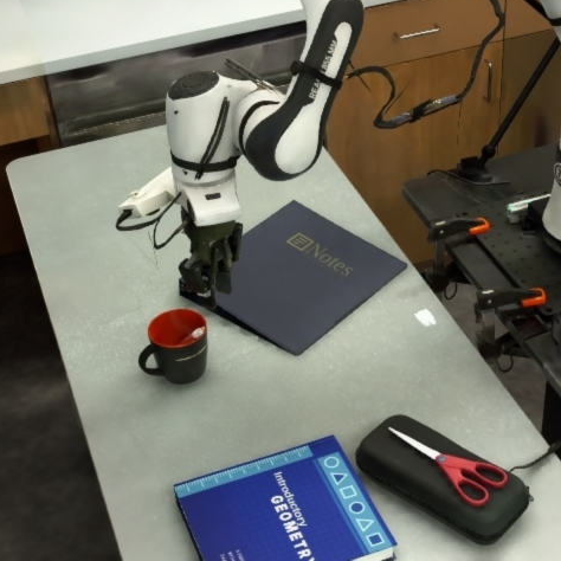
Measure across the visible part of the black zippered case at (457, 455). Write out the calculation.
Actual size: about 22.6 cm
Opposite edges: (392, 416), (533, 500)
Apparent size = sqrt((533 - 392)^2 + (500 - 416)^2) = 164 px
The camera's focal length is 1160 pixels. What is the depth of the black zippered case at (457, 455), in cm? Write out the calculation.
Depth = focal length * actual size / apparent size = 1160 * 22.6 / 164 = 159.9 cm
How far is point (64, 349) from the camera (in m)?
1.861
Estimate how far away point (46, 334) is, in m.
3.090
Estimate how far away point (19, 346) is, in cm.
305.9
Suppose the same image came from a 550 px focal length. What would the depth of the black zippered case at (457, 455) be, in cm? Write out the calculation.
Depth = focal length * actual size / apparent size = 550 * 22.6 / 164 = 75.8 cm
